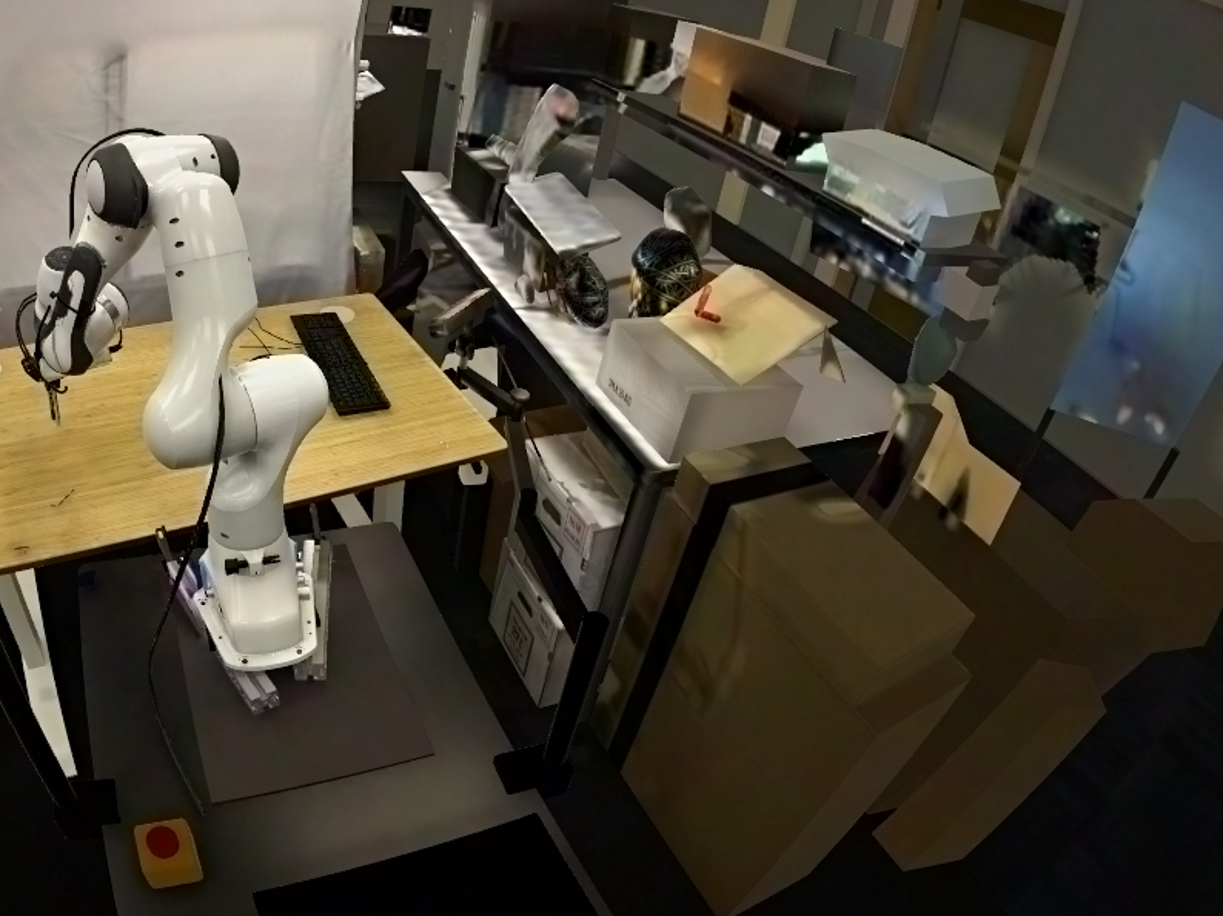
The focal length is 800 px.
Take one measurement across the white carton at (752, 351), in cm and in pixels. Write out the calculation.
Physical size ≈ 47.1 cm
Edge pixels: (621, 412), (831, 316)
Apparent size = √((831 − 621)² + (412 − 316)²) = 231 px
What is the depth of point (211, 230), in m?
0.867
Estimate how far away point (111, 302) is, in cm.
116.1
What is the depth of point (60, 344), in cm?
106.5
